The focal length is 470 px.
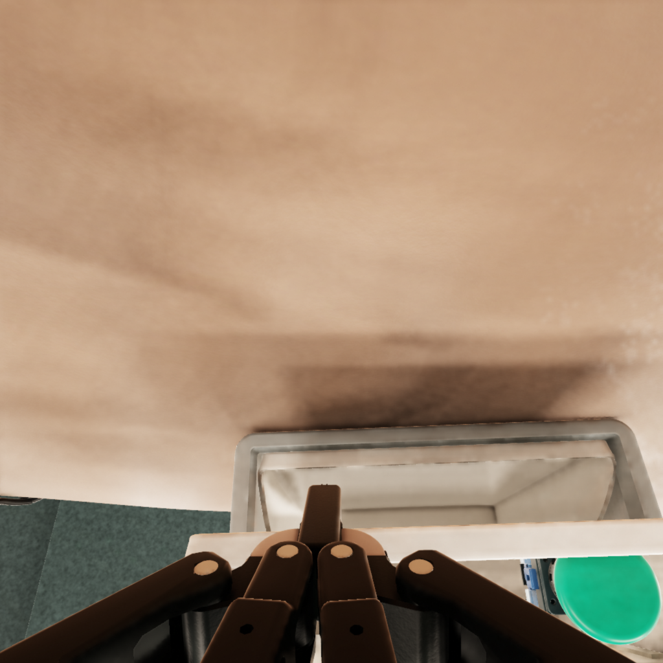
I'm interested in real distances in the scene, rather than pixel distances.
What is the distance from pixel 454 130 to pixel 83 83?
9.0 centimetres

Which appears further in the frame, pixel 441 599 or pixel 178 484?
pixel 178 484

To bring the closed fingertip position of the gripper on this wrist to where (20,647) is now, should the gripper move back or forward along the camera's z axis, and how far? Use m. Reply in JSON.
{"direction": "back", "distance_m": 0.073}

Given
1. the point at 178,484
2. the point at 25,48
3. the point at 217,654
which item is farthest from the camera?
the point at 178,484

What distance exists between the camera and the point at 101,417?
1.088ft

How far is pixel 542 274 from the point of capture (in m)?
0.174

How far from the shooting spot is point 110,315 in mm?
205

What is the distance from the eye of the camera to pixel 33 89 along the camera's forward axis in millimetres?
112

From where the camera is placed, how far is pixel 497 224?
0.492 feet

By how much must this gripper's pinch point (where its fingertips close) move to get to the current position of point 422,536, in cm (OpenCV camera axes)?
(3.7, 1.7, 2.1)

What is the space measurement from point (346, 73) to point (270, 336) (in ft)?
0.431

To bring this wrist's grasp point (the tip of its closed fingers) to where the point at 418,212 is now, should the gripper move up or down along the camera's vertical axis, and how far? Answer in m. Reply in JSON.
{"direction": "up", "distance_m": 0.097}

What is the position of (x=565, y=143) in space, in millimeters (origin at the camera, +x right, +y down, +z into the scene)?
(61, -49, 122)

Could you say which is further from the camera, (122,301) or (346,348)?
(346,348)

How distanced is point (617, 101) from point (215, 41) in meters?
0.094

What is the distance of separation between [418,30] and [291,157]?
0.145 feet

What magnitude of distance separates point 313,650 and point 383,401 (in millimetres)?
190

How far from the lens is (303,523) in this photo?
0.428 ft

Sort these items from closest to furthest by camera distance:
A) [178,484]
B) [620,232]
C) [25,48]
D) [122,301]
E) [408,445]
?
1. [25,48]
2. [620,232]
3. [122,301]
4. [408,445]
5. [178,484]

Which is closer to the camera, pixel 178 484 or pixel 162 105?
pixel 162 105

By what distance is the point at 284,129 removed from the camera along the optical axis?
4.70 inches

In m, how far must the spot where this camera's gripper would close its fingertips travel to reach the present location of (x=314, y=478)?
0.272

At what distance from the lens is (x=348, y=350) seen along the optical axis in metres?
0.231

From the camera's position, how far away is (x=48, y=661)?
8.2 centimetres

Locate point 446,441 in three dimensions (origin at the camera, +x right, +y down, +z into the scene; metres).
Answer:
(0.083, 0.079, 0.338)

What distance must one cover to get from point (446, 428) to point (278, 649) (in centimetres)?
27.5

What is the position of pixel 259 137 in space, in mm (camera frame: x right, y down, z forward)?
(-19, -50, 122)
